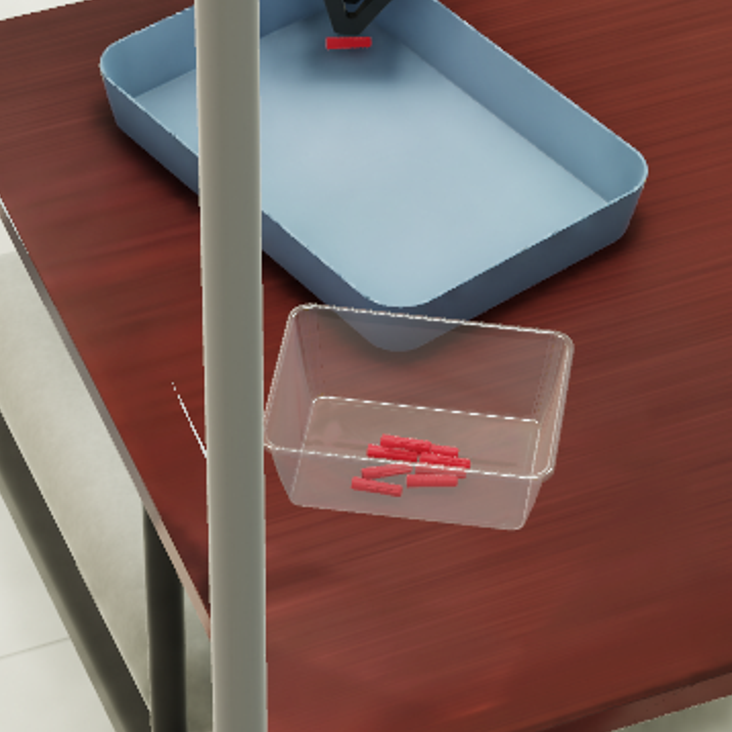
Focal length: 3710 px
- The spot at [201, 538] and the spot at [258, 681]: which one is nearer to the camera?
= spot at [258, 681]
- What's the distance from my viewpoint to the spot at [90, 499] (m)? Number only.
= 2.60
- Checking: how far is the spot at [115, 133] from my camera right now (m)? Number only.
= 2.03
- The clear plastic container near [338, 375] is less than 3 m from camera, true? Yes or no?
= Yes
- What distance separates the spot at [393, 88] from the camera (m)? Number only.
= 2.06
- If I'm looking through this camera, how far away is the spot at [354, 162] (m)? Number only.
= 2.01
